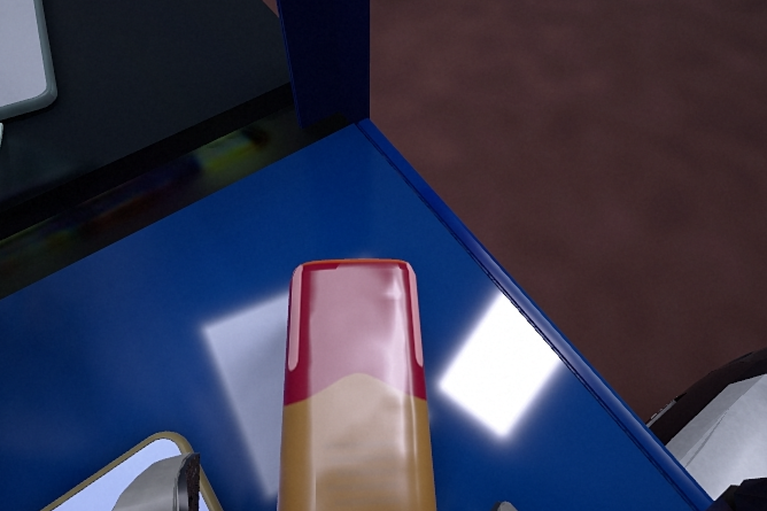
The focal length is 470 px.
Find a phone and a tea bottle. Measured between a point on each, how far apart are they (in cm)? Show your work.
Phone: at (5, 59), depth ≈ 32.6 cm
Tea bottle: at (336, 393), depth ≈ 16.4 cm
Difference in the image plane ≈ 29.7 cm
Depth difference = 32.6 - 16.4 = 16.2 cm
Straight-line distance = sqrt(difference in the image plane^2 + depth difference^2) = sqrt(29.7^2 + 16.2^2) = 33.8 cm
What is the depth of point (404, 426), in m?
0.160
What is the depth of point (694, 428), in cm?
61.3
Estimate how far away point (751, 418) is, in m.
0.593
